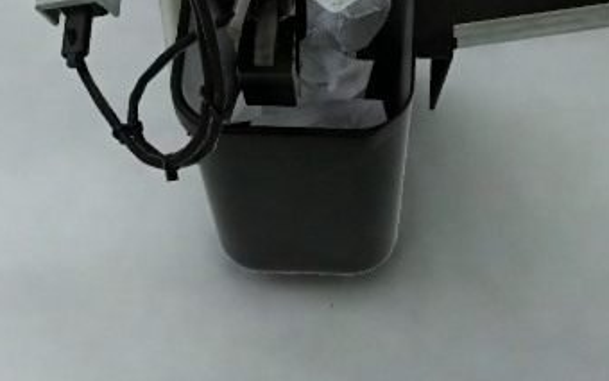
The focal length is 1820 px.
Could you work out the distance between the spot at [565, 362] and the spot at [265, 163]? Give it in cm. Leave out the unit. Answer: 21.4
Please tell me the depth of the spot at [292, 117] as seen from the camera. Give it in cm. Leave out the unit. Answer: 105.0
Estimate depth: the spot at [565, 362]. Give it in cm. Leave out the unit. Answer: 101.6
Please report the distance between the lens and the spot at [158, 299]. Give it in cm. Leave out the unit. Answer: 104.5
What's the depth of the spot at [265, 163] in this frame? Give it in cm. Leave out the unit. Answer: 93.5
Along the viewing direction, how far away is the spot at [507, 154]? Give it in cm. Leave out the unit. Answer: 109.2
